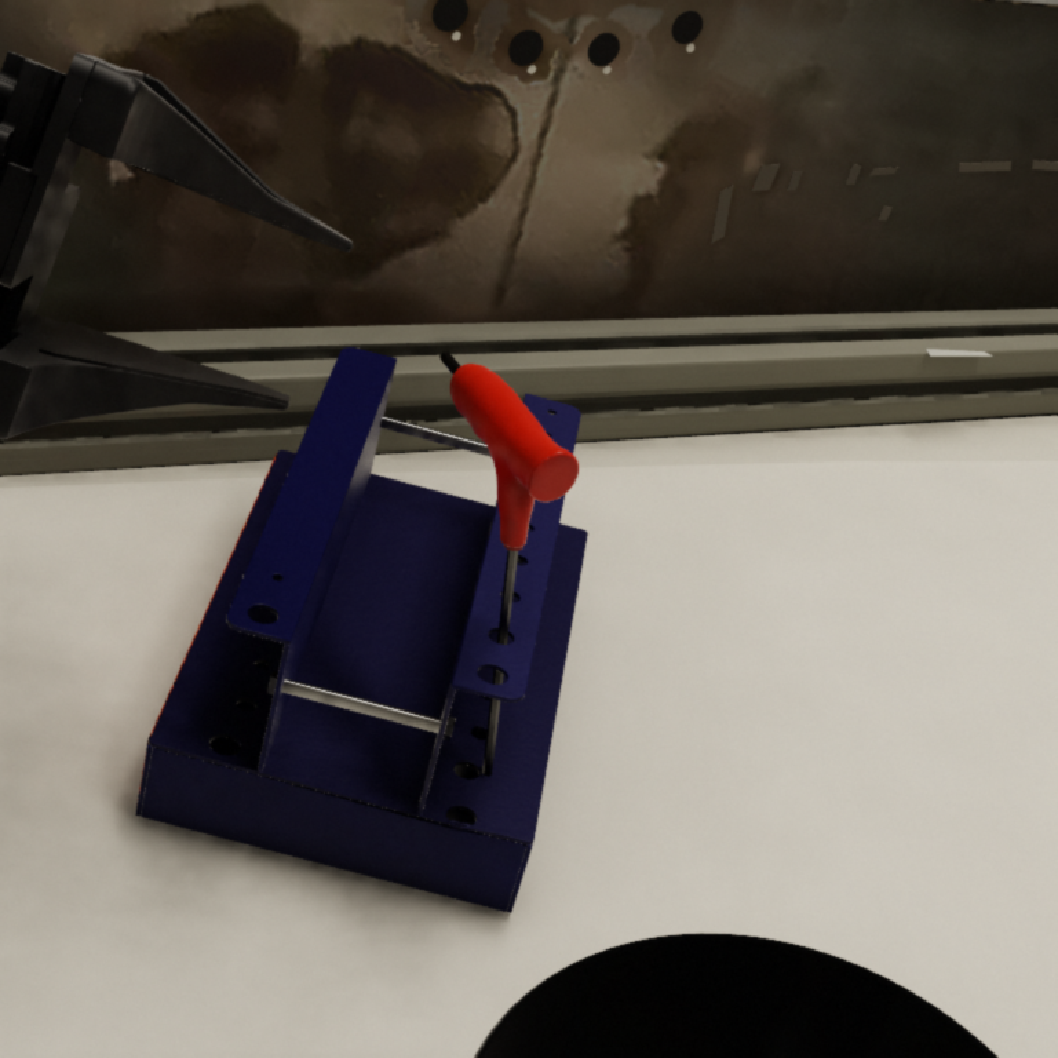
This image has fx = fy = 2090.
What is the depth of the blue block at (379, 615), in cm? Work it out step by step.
Physical size ≈ 12.2 cm
Edge pixels: (222, 575), (564, 664)
Size in pixels = √((564 − 222)² + (664 − 575)²) = 353 px
Distance from the camera = focal length × physical size / size in pixels = 2090 × 12.2 / 353 = 72.2 cm
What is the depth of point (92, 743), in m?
0.680
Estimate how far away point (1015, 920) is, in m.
0.716
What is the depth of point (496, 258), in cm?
91.2
